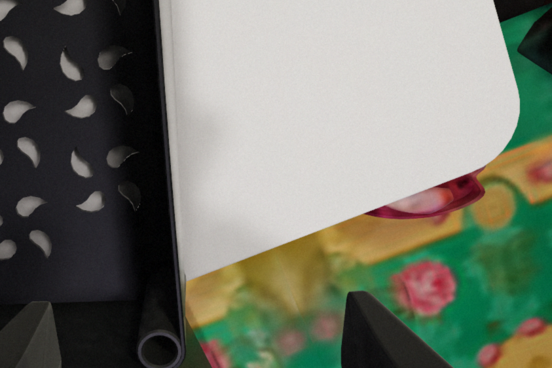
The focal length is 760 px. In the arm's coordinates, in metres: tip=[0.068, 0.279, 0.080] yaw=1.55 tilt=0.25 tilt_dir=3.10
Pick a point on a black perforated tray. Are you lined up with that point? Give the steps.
Black perforated tray: pixel (107, 280)
Going straight down, the gripper lands at: (193, 98)
Gap right in the picture: about -0.033 m
Gap up in the picture: about -0.065 m
Picture right, in the arm's axes = (cos(yaw), sin(yaw)) = (cos(1.55), sin(1.55)) = (0.021, 1.000)
Picture up, in the arm's axes = (-sin(yaw), cos(yaw)) = (-1.000, 0.021)
Move = gap right * picture right + gap up * picture up = -0.033 * (0.021, 1.000) + (-0.065) * (-1.000, 0.021) = (0.064, -0.034) m
New position = tip + move = (0.068, 0.279) + (0.064, -0.034) = (0.132, 0.245) m
Distance to move = sqrt(0.064^2 + (-0.034)^2) = 0.072 m
Lined up (within 0.02 m)? 0.072 >= 0.02, so no
